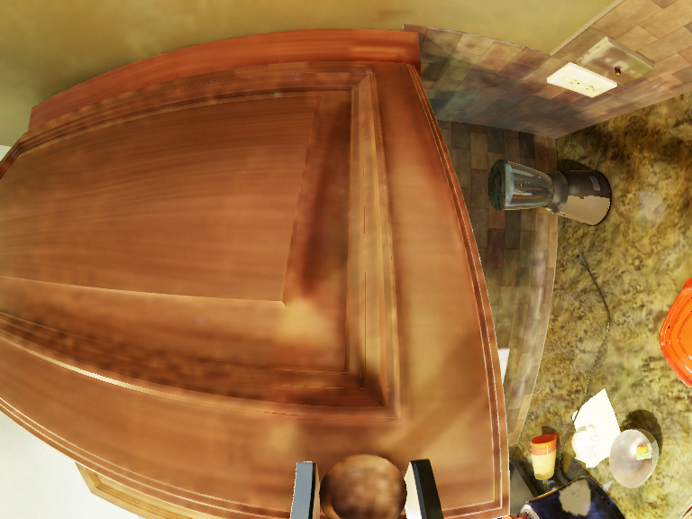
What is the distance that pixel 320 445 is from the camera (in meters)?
0.110

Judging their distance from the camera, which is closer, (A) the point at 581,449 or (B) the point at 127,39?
(B) the point at 127,39

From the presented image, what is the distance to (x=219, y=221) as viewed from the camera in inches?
7.02

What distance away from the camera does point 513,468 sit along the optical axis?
2.285 feet

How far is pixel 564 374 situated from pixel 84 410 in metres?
0.938

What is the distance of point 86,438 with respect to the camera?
100 mm

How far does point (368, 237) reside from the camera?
171mm

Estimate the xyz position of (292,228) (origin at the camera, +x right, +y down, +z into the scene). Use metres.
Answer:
(-0.031, -0.018, 0.174)

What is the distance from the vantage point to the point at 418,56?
0.334m

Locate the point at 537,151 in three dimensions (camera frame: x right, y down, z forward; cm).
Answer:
(53.2, -29.9, 70.1)

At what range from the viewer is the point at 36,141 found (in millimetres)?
298

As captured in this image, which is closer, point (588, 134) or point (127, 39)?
point (127, 39)

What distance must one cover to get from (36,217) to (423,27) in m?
0.510

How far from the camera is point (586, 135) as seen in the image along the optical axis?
560 millimetres

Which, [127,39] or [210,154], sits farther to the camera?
[127,39]

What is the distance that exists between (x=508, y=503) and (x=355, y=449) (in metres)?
0.079

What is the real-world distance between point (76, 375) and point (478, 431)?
0.212 m
